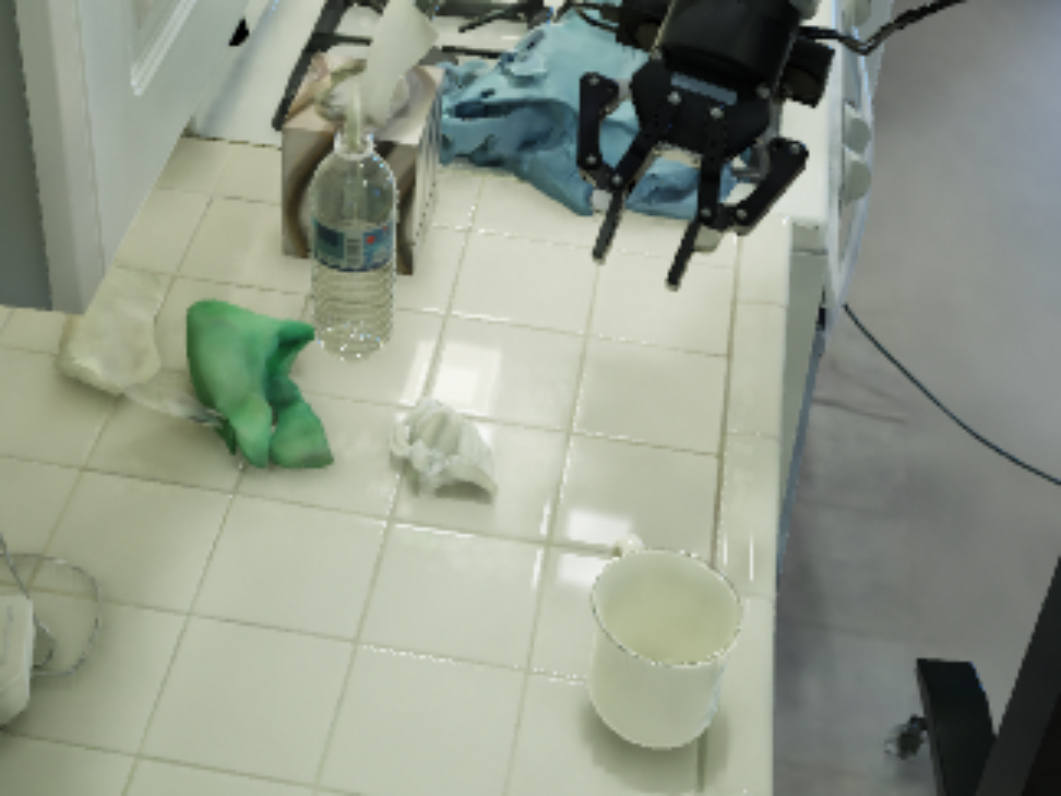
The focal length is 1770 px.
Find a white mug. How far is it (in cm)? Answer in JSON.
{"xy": [653, 627], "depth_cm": 111.0}
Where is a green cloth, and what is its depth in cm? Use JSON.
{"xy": [217, 345], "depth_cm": 128.7}
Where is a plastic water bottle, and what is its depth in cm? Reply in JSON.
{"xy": [361, 198], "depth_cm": 124.9}
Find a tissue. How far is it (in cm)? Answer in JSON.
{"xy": [407, 40], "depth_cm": 133.6}
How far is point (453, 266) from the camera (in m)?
1.443
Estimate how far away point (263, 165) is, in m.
1.544
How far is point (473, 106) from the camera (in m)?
1.538
